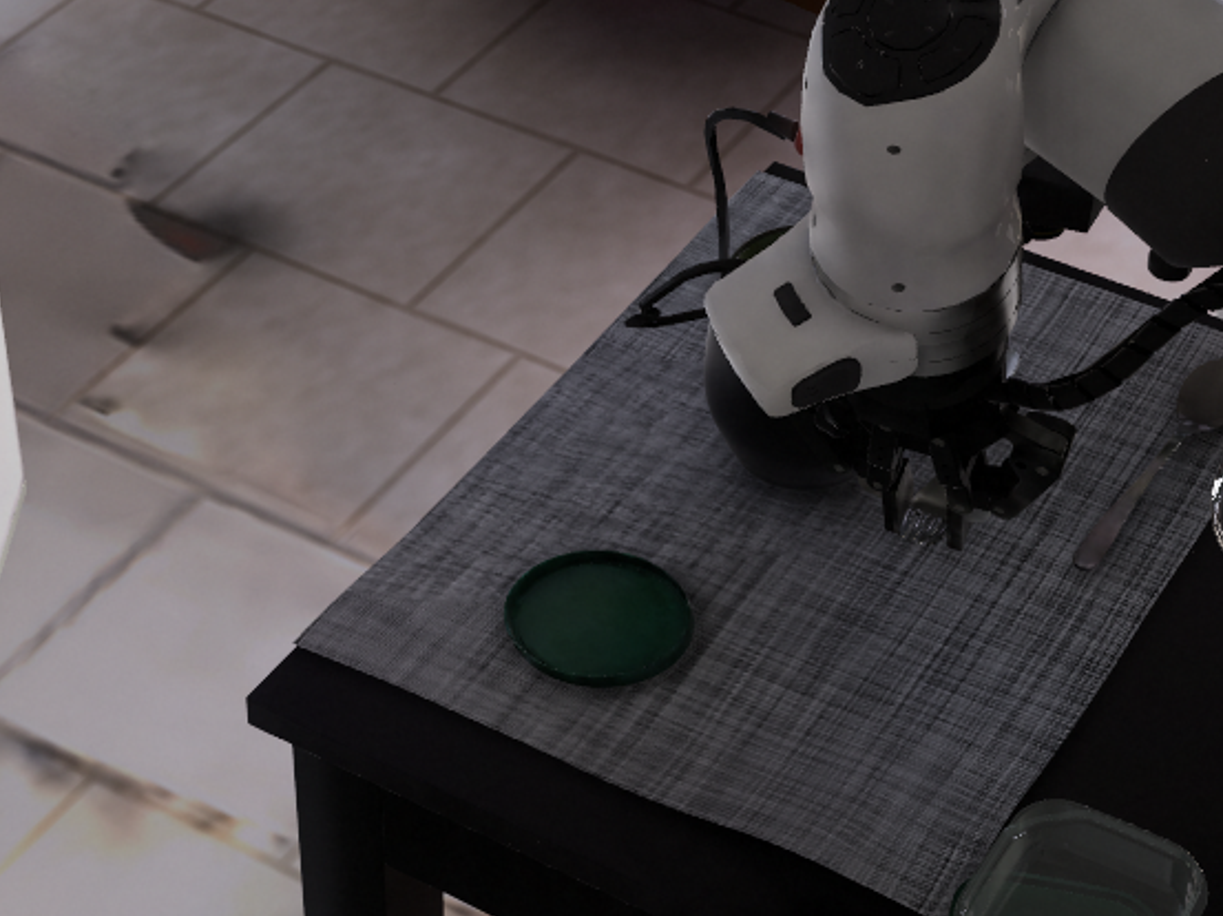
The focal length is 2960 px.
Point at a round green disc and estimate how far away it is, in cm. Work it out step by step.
Pixel: (613, 640)
Opposite edges: (504, 619), (693, 619)
Size in pixels = 693 - 504 = 189 px
Real size ~ 8.9 cm
Depth = focal length * real size / size in pixels = 2960 * 8.9 / 189 = 139.4 cm
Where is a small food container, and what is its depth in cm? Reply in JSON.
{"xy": [1091, 901], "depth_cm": 126.0}
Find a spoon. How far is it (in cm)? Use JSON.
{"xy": [1210, 403], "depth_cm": 152.7}
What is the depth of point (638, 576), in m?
1.42
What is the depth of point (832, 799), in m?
1.30
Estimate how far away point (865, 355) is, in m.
1.21
